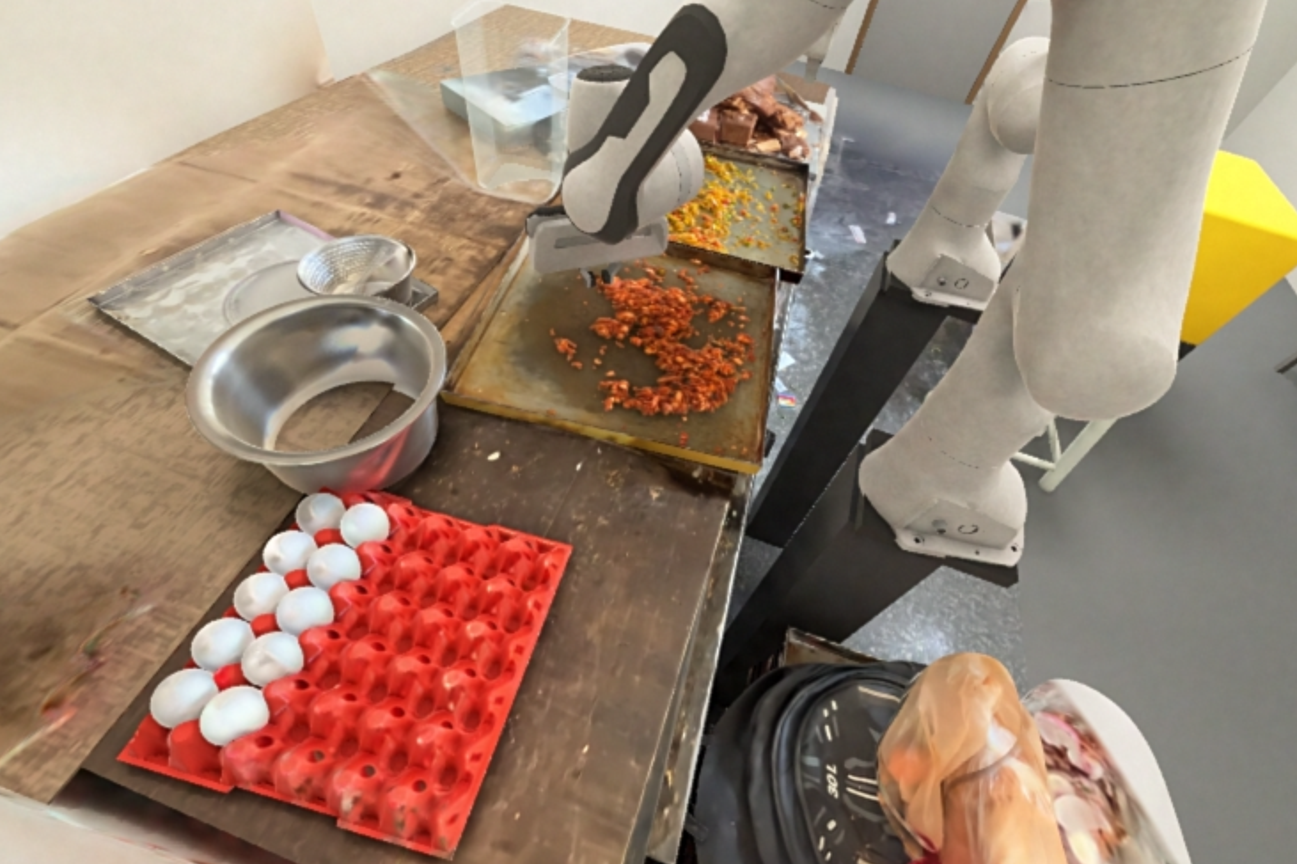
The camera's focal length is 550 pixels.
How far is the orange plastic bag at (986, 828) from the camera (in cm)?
68.3
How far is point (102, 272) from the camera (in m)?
0.824
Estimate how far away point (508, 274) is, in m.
0.890
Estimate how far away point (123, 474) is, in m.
0.624
